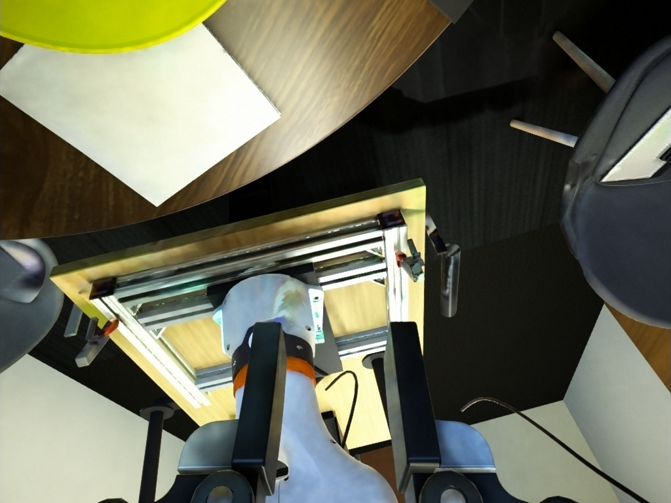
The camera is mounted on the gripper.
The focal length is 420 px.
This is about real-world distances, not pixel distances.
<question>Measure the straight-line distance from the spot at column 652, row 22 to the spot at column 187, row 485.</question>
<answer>around 74.7 inches</answer>
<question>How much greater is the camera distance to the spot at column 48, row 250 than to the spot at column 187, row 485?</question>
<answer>around 40.9 inches</answer>
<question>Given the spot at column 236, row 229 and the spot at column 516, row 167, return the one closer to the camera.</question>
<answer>the spot at column 236, row 229</answer>
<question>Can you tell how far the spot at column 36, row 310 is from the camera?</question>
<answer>around 47.5 inches</answer>
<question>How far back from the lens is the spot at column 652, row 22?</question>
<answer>around 55.4 inches</answer>
